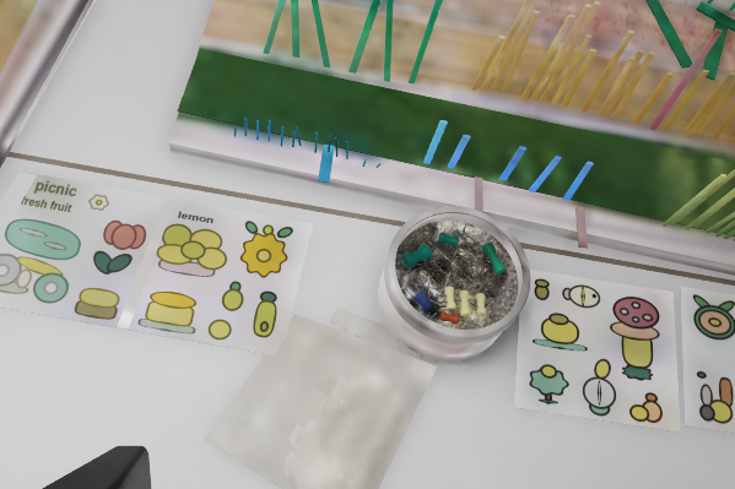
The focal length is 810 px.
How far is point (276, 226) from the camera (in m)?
0.38
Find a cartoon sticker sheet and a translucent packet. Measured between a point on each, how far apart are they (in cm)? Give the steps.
Cartoon sticker sheet: at (117, 273), depth ≈ 36.1 cm
Translucent packet: at (362, 390), depth ≈ 34.5 cm
Gap in the image plane ≈ 11.9 cm
Depth gap = 36.1 - 34.5 = 1.6 cm
Straight-line distance = √(gap in the image plane² + depth gap²) = √(11.9² + 1.6²) = 12.0 cm
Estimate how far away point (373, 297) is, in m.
0.37
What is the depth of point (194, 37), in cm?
41.9
